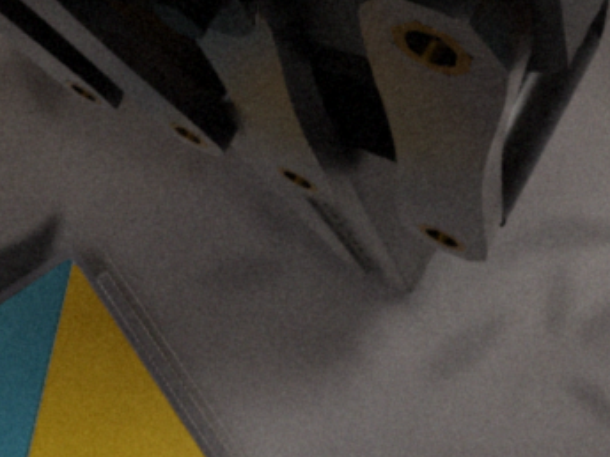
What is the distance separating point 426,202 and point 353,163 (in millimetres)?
19

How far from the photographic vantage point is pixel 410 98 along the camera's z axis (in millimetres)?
70

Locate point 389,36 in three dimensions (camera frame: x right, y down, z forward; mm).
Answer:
(6, -13, 62)

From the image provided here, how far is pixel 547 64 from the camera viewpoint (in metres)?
0.06

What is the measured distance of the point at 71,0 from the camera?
0.10m

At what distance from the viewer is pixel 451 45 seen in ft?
0.19

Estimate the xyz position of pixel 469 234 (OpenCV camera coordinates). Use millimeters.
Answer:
(17, 1, 95)

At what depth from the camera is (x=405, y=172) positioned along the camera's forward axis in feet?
0.28

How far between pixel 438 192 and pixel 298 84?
0.02 m

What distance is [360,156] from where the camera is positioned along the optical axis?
0.10 m

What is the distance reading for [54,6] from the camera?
96 millimetres

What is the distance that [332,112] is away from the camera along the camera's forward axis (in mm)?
106

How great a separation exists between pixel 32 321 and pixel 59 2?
0.08m

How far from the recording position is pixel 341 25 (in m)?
0.08

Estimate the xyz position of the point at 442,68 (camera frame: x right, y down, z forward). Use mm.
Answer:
(9, -11, 62)
